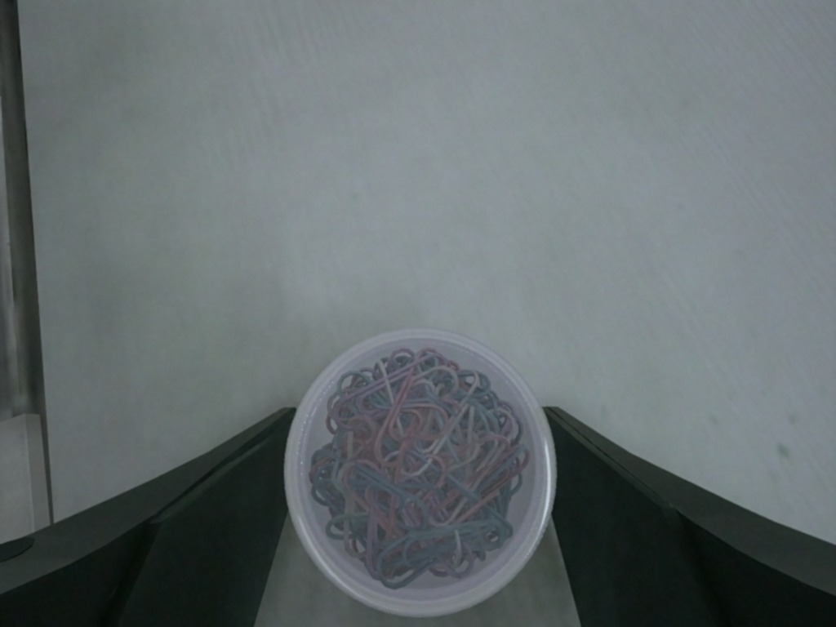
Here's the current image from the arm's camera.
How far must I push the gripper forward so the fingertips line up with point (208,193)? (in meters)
Roughly 0.076 meters.
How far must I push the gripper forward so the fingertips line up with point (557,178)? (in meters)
Roughly 0.082 meters.
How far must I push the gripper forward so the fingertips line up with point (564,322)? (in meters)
Roughly 0.030 meters.
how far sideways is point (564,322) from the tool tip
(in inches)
That's 2.0 inches right.
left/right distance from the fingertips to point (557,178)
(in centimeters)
About 5.4 centimeters right.
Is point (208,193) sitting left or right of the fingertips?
Left, judging by the image.
